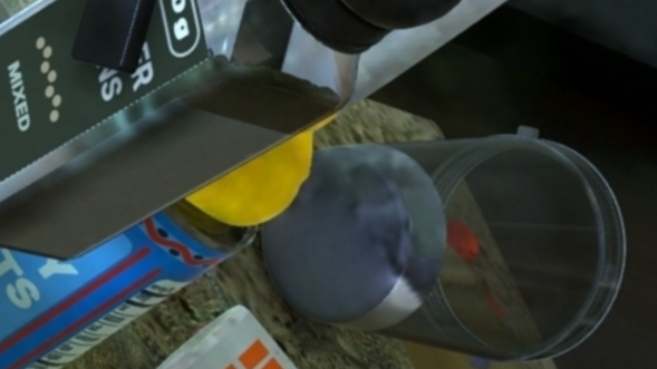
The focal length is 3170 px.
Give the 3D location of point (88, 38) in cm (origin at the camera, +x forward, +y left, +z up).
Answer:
(87.3, 6.6, 4.0)

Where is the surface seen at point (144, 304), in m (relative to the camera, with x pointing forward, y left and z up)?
(1.020, 0.059, -0.039)

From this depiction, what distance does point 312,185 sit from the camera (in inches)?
50.96

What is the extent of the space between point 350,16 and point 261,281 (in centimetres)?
46.1

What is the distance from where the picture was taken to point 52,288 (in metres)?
1.00

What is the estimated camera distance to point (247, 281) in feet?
4.22

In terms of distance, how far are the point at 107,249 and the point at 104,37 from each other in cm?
14.0

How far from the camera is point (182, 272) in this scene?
100.8cm

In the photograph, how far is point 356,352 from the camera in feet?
4.39

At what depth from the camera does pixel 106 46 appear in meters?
0.87

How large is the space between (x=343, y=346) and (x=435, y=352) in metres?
0.31

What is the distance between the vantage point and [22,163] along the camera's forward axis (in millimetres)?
891

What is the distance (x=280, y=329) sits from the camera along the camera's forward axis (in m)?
1.29
